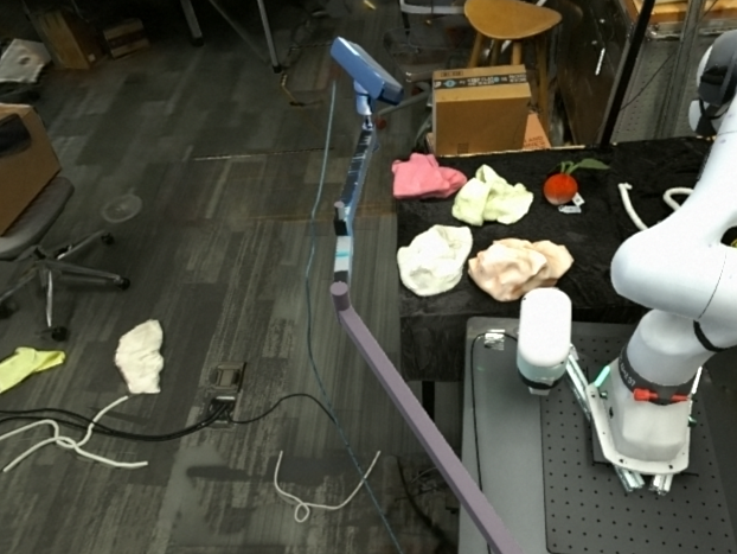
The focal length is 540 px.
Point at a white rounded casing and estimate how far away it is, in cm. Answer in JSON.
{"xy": [546, 364], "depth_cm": 91.5}
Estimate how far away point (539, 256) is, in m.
1.227
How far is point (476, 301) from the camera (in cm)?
128.5
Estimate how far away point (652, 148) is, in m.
1.534
